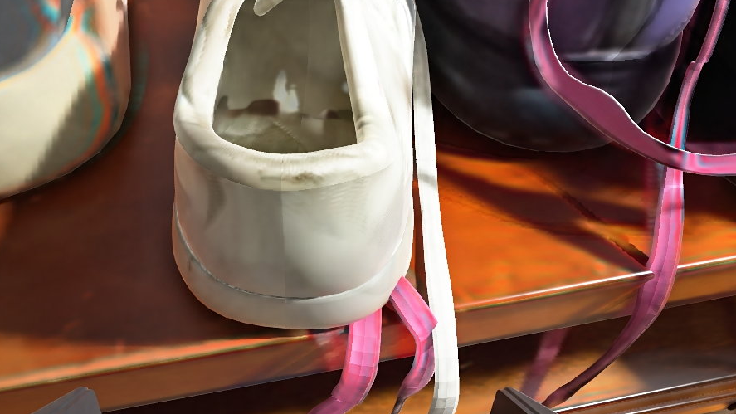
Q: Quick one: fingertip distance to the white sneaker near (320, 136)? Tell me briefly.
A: roughly 8.2 centimetres
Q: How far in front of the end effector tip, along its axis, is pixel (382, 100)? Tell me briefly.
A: 5.1 centimetres along the approach axis.
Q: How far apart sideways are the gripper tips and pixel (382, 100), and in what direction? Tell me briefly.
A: Should be 2.0 centimetres right.
